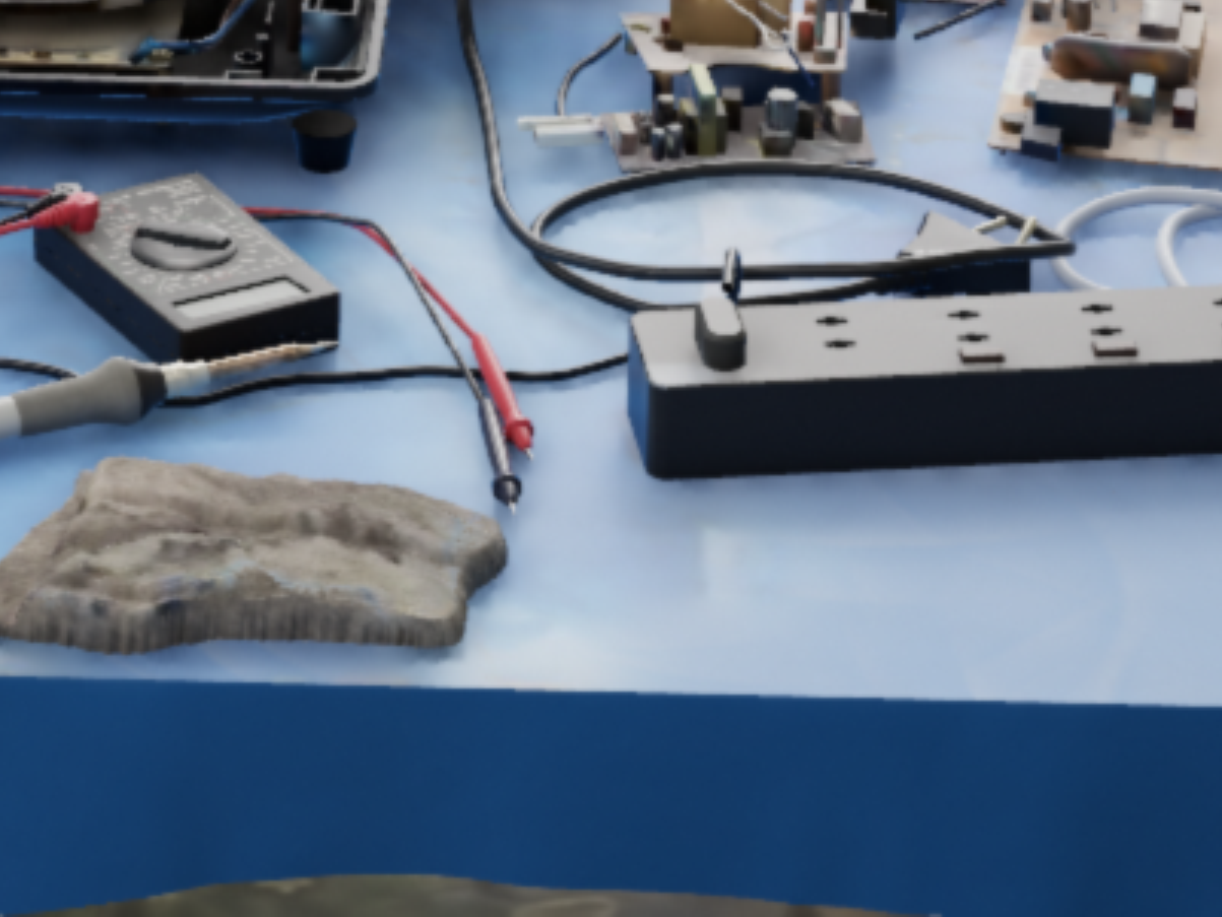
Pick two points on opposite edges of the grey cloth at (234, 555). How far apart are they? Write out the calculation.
Real span ≈ 18.3 cm
Edges: (6, 555), (508, 555)
Span in the image = 508 − 6 = 502 px
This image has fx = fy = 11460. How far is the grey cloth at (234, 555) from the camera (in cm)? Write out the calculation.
Distance from the camera = focal length × real span / span in the image = 11460 × 18.3 / 502 = 417.8 cm
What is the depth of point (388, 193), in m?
4.46
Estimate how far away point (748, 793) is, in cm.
410.4
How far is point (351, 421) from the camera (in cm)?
428.6
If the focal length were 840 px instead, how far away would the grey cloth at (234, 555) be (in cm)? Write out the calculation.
Distance from the camera = focal length × real span / span in the image = 840 × 18.3 / 502 = 30.6 cm
